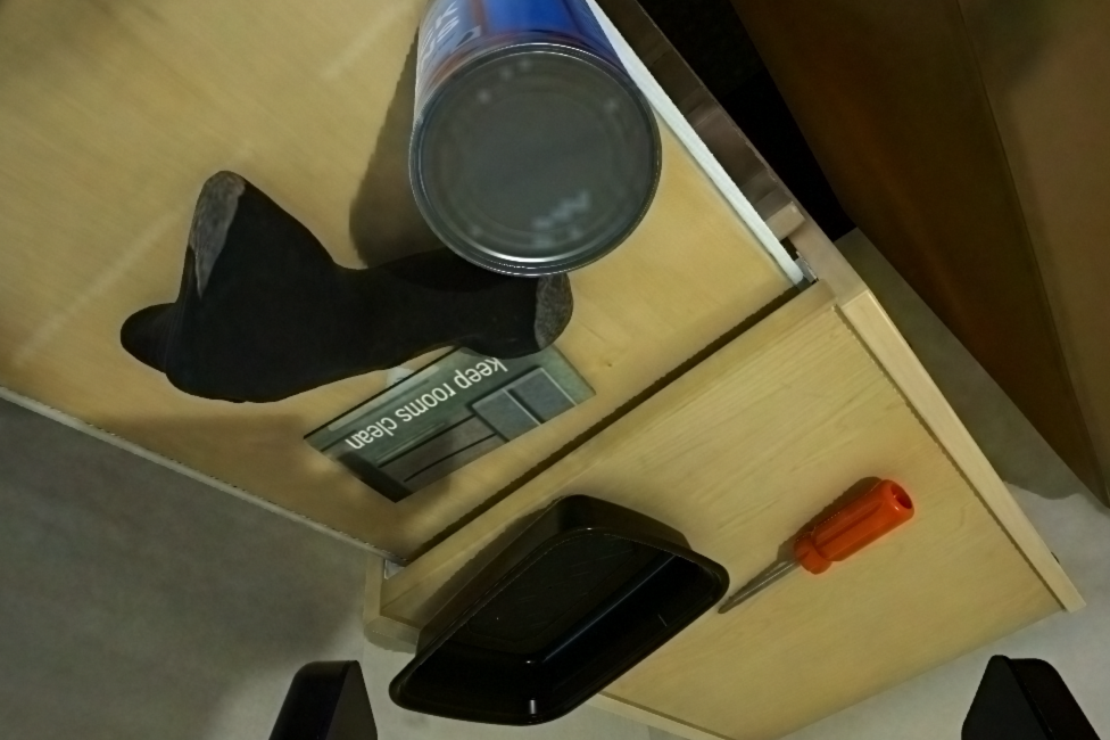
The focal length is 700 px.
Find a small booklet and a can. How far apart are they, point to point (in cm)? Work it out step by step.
Small booklet: at (482, 393), depth: about 40.8 cm
Can: at (552, 130), depth: about 20.5 cm
Difference in the image plane: about 10.8 cm
Depth difference = 40.8 - 20.5 = 20.3 cm
Straight-line distance = sqrt(difference in the image plane^2 + depth difference^2) = sqrt(10.8^2 + 20.3^2) = 23.0 cm
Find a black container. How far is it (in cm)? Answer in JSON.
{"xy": [537, 657], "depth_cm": 54.6}
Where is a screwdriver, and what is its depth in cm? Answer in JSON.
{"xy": [833, 536], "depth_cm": 48.1}
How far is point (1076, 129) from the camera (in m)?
0.37
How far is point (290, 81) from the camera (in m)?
0.28
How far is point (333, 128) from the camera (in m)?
0.30
